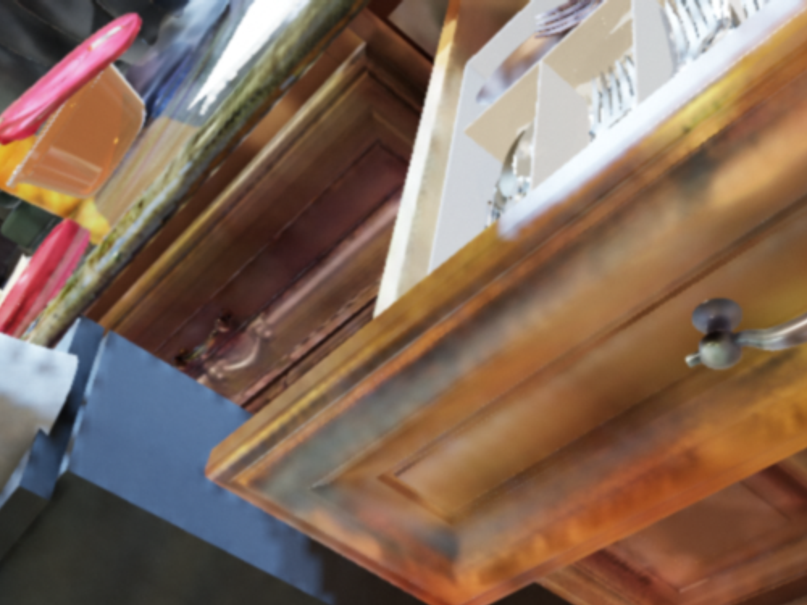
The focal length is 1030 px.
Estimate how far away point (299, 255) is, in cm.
88.6
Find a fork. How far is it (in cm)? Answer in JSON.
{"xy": [702, 28], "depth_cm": 51.5}
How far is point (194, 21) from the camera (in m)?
1.159
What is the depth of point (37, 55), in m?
1.311
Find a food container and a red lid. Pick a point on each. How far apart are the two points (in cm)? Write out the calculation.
Food container: at (78, 171), depth ≈ 109.0 cm
Red lid: at (113, 44), depth ≈ 104.8 cm
Difference in the image plane ≈ 13.1 cm
Depth difference = 109.0 - 104.8 = 4.2 cm
Distance = sqrt(difference in the image plane^2 + depth difference^2) = sqrt(13.1^2 + 4.2^2) = 13.8 cm
